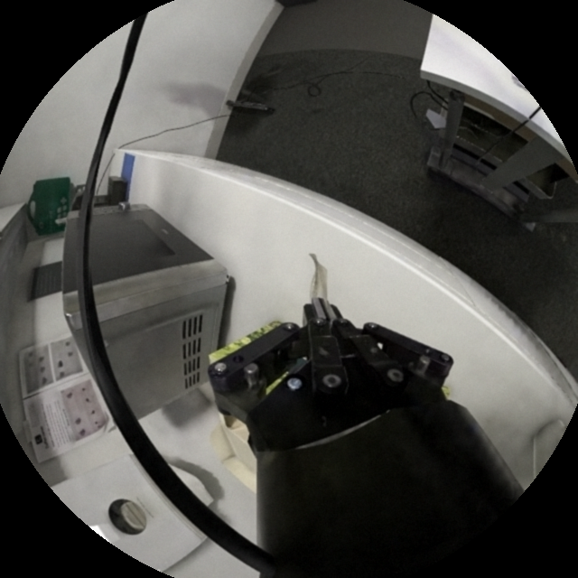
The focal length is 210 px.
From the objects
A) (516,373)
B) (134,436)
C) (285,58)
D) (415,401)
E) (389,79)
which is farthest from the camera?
(285,58)

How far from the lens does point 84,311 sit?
0.037 m

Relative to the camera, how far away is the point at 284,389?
76mm

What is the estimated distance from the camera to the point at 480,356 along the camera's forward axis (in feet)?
0.509

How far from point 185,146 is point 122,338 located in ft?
5.641

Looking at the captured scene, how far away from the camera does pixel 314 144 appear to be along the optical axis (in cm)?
106.4

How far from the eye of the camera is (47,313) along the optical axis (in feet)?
1.479

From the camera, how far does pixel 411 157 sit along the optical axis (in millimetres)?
796

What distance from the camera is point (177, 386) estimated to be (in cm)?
33.8

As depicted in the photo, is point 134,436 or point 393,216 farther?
point 393,216

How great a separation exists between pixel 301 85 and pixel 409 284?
156.0 centimetres

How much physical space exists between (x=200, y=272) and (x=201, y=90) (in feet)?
5.769

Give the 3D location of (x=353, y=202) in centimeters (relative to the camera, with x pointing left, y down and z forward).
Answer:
(-34.3, -45.8, 104.1)

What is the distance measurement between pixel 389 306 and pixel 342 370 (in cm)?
16.2

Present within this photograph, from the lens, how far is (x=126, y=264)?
0.779 ft

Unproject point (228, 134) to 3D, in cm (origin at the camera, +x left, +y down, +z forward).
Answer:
(51.0, -129.6, 141.7)
